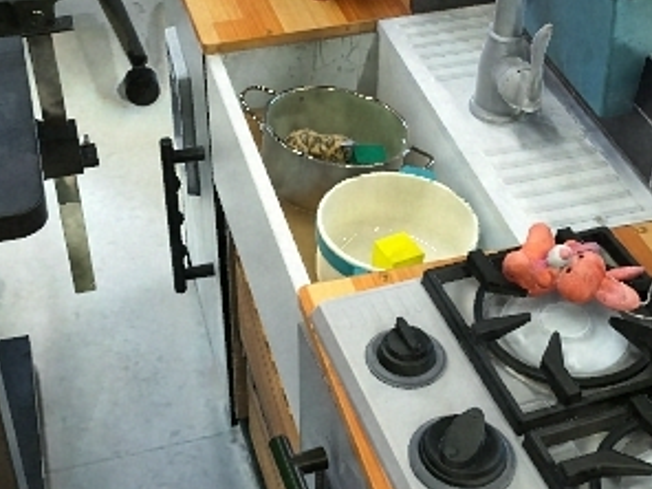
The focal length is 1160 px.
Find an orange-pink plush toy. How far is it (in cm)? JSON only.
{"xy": [564, 269], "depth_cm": 72.2}
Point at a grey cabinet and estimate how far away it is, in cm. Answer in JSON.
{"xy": [212, 241], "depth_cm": 125.6}
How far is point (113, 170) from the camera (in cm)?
185.5
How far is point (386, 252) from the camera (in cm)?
90.1
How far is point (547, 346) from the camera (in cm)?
69.3
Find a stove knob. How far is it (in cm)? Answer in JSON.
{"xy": [401, 342], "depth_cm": 70.5}
